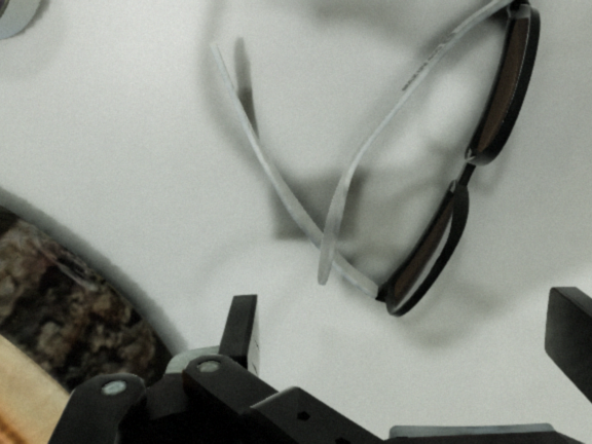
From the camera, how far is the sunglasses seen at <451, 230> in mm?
The sunglasses seen at <451, 230> sits 196 mm from the camera.
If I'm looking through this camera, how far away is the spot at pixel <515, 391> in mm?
The z-distance from the camera to the spot at pixel <515, 391> is 279 mm.
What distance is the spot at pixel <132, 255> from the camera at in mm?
The spot at pixel <132, 255> appears at a camera distance of 246 mm.
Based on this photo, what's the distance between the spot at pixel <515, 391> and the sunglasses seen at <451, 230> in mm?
Straight-line distance, the spot at pixel <515, 391> to the sunglasses seen at <451, 230>: 133 mm.
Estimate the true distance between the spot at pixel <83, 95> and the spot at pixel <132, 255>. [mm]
Between the spot at pixel <83, 95> and the spot at pixel <132, 255>, the distance is 75 mm.
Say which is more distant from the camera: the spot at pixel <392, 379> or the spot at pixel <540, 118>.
As for the spot at pixel <392, 379> and the spot at pixel <540, 118>, the farther away is the spot at pixel <392, 379>.
